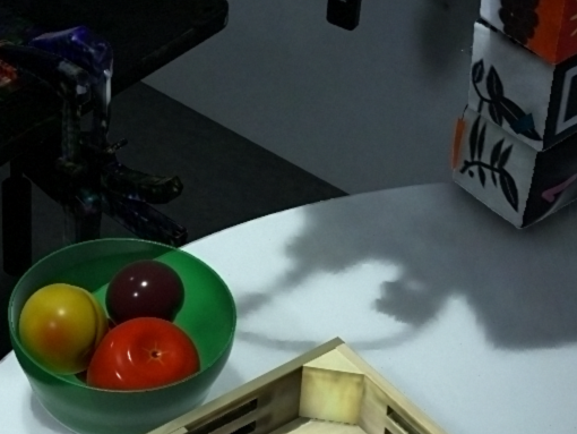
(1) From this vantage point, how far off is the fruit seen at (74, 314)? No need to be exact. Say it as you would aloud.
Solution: one hundred forty-seven centimetres
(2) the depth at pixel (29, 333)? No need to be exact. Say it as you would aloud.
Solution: one hundred forty-seven centimetres
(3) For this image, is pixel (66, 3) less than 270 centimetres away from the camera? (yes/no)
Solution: yes
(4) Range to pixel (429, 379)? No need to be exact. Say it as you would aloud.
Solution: one hundred fifty-seven centimetres
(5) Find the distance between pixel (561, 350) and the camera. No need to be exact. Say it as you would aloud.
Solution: one hundred sixty centimetres
